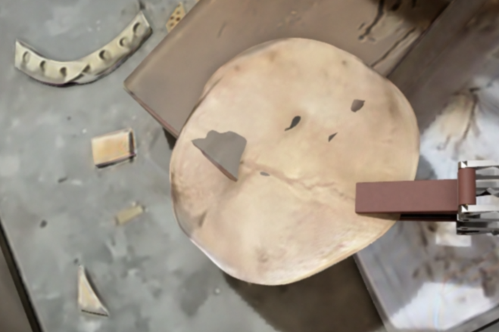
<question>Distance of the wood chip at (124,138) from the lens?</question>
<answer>20.6 in</answer>
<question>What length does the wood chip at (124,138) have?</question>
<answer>1.7 in</answer>
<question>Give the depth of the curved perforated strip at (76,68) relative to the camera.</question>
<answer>21.8 in</answer>
